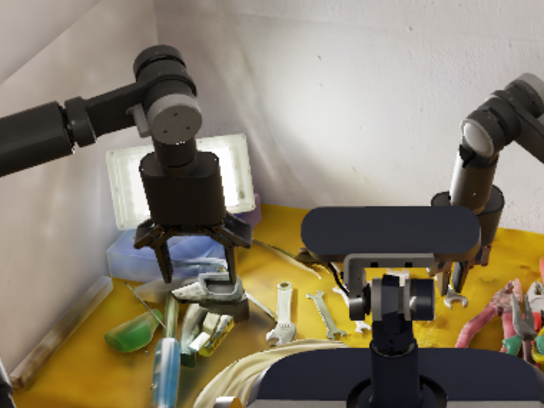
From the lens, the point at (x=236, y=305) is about 2.32 meters away.
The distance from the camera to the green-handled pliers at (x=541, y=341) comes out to 2.20 meters.
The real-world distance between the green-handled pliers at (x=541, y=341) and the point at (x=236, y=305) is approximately 0.40 meters.
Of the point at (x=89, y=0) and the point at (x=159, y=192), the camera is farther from the point at (x=89, y=0).
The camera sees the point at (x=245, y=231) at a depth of 2.09 meters.
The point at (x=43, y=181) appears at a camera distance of 2.27 meters.
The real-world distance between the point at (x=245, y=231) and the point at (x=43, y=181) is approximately 0.33 meters.
